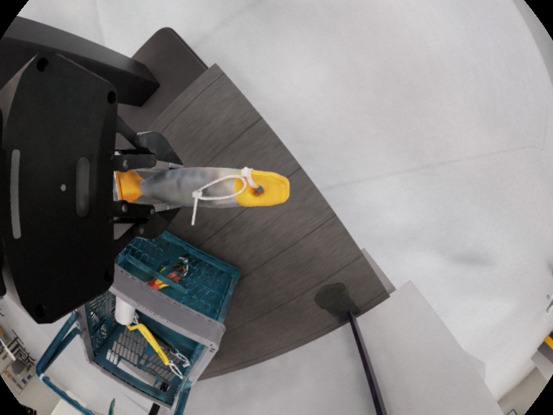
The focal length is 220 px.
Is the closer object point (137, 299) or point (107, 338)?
point (137, 299)

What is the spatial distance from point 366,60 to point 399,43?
27.6 centimetres

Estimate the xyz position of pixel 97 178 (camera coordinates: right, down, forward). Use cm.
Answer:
(-6.4, -1.0, 6.1)

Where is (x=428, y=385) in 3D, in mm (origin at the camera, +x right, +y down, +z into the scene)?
(186, 218, 165)

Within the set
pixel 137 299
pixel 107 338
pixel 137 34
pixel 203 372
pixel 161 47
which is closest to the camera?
pixel 137 299

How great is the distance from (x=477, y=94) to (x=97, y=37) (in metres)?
2.663

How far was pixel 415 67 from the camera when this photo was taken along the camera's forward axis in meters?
0.926

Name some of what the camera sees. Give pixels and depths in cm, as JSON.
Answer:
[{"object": "blue crate", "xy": [194, 322], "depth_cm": 19.4}, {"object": "paint roller", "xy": [124, 310], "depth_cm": 30.9}]

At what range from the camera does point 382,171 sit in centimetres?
111.3

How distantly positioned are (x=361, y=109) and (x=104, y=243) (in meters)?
1.206

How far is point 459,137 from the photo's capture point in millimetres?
1023

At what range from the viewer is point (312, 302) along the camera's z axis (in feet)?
1.127

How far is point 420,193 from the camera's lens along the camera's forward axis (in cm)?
113.9

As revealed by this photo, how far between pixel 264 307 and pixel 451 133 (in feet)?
4.702

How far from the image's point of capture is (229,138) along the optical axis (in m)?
0.274

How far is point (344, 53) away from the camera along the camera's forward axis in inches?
36.99

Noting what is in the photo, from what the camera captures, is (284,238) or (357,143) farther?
(357,143)

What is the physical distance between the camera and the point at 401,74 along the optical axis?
94.9cm
